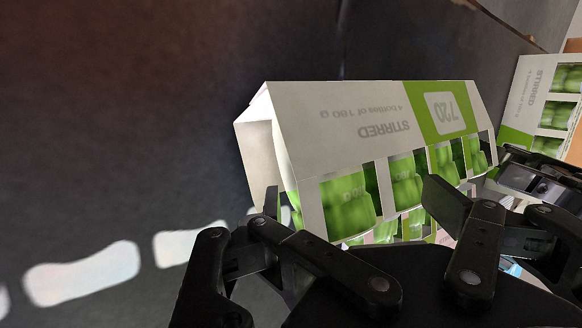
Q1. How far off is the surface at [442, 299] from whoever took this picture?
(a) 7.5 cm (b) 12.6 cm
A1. (a)

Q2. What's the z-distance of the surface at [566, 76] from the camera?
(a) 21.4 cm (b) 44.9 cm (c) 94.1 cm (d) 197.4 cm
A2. (b)

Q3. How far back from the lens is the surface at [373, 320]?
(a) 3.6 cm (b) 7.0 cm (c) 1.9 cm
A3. (b)

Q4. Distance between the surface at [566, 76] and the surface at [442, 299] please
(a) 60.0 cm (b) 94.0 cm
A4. (a)

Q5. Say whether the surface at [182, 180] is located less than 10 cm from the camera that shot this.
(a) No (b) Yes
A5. (a)

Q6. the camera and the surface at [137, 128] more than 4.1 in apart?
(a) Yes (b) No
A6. (a)

